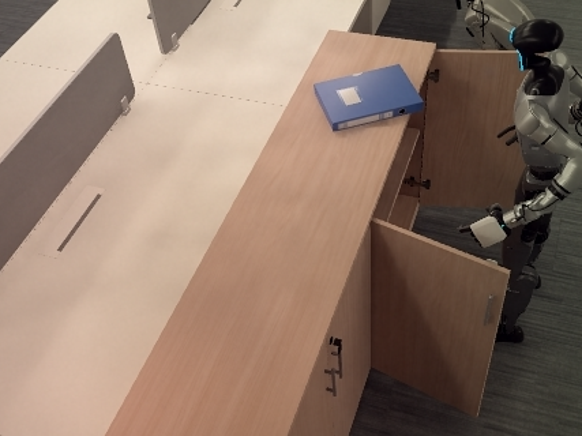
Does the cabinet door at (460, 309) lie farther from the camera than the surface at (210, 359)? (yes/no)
yes
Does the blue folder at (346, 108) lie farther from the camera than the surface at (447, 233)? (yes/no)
no
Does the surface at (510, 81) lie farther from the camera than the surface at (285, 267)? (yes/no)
yes
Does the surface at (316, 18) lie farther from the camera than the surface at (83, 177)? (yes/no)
yes
